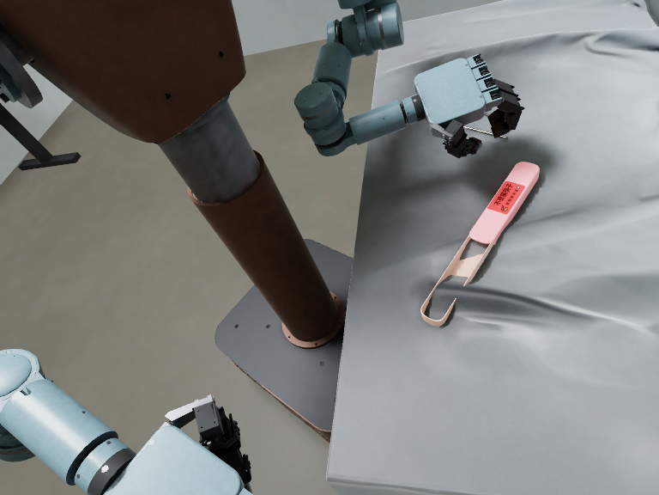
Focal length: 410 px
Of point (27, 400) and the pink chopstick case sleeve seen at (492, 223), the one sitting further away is the pink chopstick case sleeve seen at (492, 223).
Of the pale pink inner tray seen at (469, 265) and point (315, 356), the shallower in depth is the pale pink inner tray seen at (469, 265).
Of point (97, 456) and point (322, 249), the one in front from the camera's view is point (97, 456).
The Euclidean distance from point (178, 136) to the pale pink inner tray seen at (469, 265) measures 50 centimeters.
